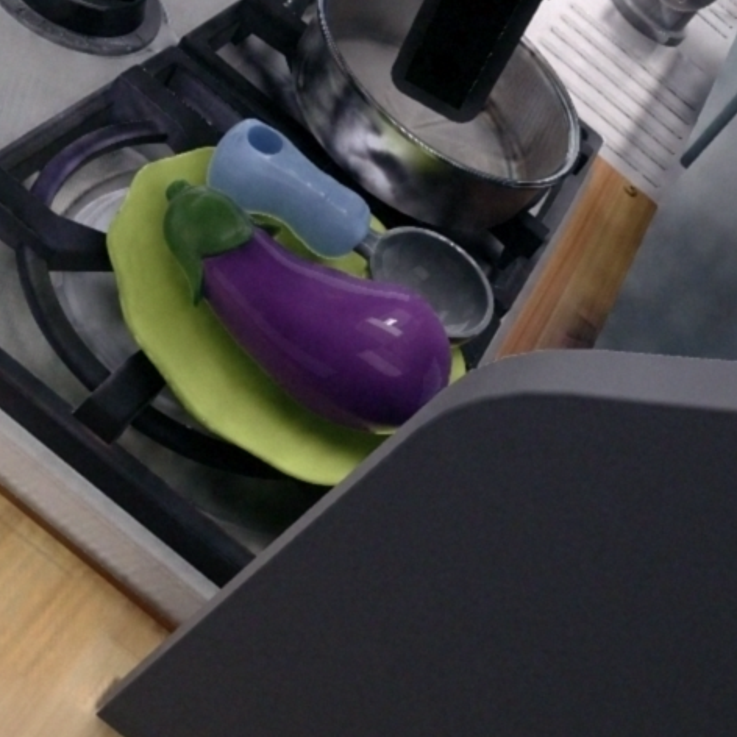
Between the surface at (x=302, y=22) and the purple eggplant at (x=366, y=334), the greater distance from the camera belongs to the surface at (x=302, y=22).
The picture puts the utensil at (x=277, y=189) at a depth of 0.269m.
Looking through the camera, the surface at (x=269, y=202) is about 0.272m away.
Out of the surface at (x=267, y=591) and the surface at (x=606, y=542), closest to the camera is the surface at (x=606, y=542).
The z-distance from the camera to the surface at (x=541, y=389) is 0.136m.
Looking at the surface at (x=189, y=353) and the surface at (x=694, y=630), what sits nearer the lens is the surface at (x=694, y=630).
